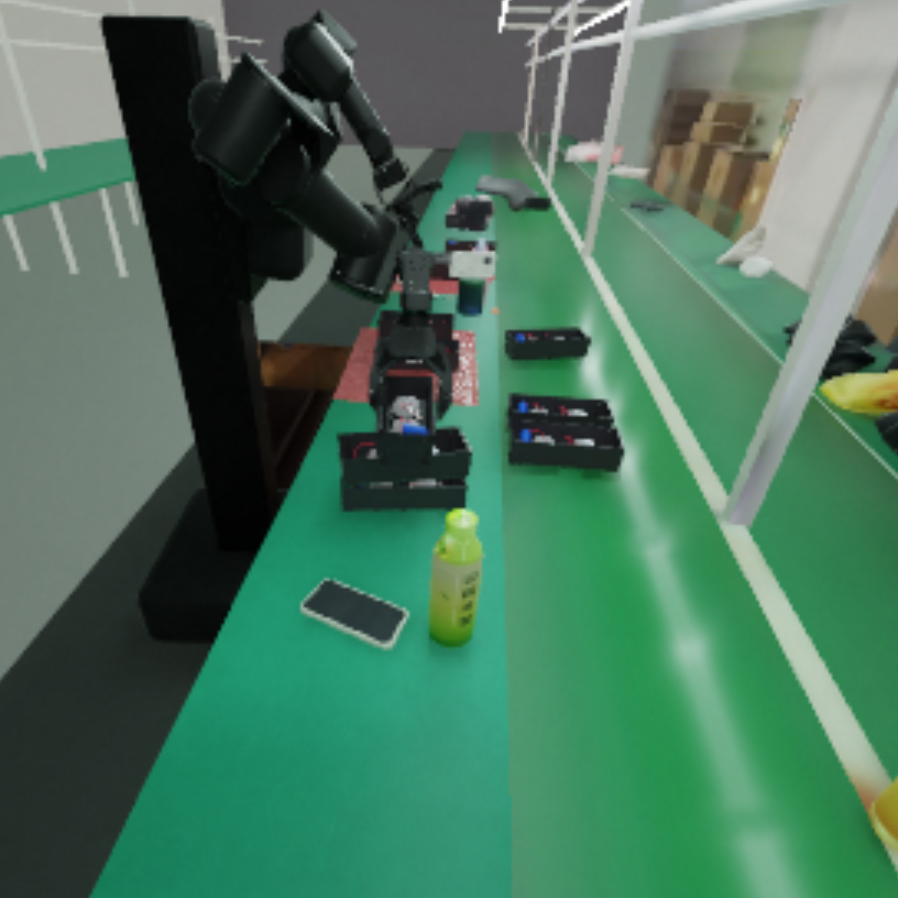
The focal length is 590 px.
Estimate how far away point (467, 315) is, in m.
1.949
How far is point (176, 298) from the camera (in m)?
1.294
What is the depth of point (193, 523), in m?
1.834
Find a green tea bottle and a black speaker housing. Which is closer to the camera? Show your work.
Green tea bottle: pixel (450, 569), depth: about 72.0 cm
Black speaker housing: pixel (595, 453), depth: about 116.1 cm
Compare the depths: 72.0 < 116.1
Closer to the camera: green tea bottle
